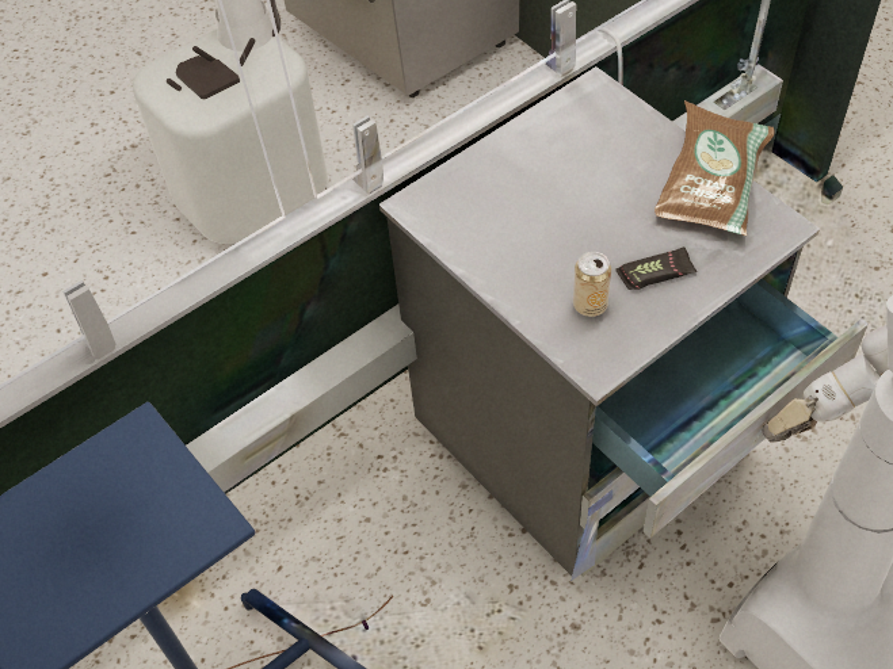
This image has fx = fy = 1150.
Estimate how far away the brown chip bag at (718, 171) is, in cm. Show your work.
True size: about 15.8 cm
Opposite edges: (676, 159), (753, 181)
Apparent size = sqrt((753 - 676)^2 + (181 - 159)^2) = 80 px
Depth = focal length * true size / apparent size = 1150 * 15.8 / 80 = 227.1 cm
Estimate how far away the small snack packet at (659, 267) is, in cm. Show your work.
True size: about 13.9 cm
Opposite edges: (622, 279), (689, 259)
Apparent size = sqrt((689 - 622)^2 + (279 - 259)^2) = 70 px
Depth = focal length * true size / apparent size = 1150 * 13.9 / 70 = 228.4 cm
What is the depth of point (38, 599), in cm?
170.8
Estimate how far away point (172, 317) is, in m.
2.096
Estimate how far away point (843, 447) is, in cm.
291.7
